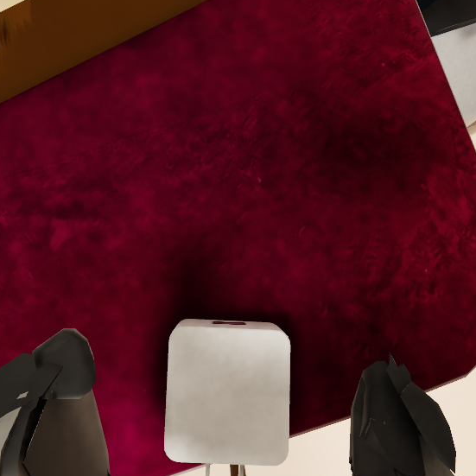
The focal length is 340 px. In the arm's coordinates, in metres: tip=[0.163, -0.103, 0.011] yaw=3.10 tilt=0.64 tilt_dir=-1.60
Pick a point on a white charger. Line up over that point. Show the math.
White charger: at (236, 397)
Going straight down, the gripper lands at: (226, 350)
Offset right in the image ≈ 0.004 m
Offset up in the image ≈ -0.017 m
Image right, in the arm's axes = (cos(yaw), sin(yaw)) = (cos(3.10), sin(3.10)) = (-0.999, 0.042)
Image up, in the arm's axes = (-sin(yaw), cos(yaw)) = (-0.042, -0.999)
Move = offset right × image right + offset up × image up = 0.004 × (-0.999, 0.042) + (-0.017) × (-0.042, -0.999) = (-0.003, 0.017) m
Goal = tip + move = (0.163, -0.103) + (-0.003, 0.017) = (0.160, -0.086) m
Length of the move = √((-0.003)² + 0.017²) = 0.017 m
Lined up already (within 0.02 m)? 0.017 < 0.02, so yes
